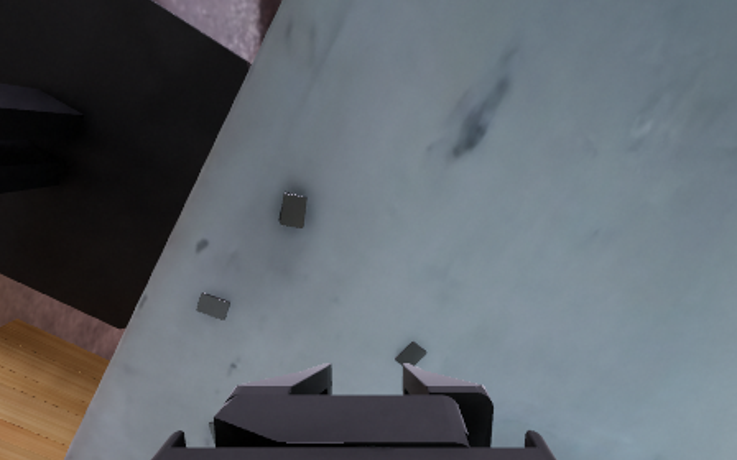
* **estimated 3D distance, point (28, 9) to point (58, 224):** 36.2 cm
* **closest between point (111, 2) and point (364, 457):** point (364, 457)
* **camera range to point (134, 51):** 71.6 cm
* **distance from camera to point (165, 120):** 73.9 cm
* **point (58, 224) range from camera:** 77.7 cm
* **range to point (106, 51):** 71.5 cm
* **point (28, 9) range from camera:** 70.2 cm
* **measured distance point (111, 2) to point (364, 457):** 85.5 cm
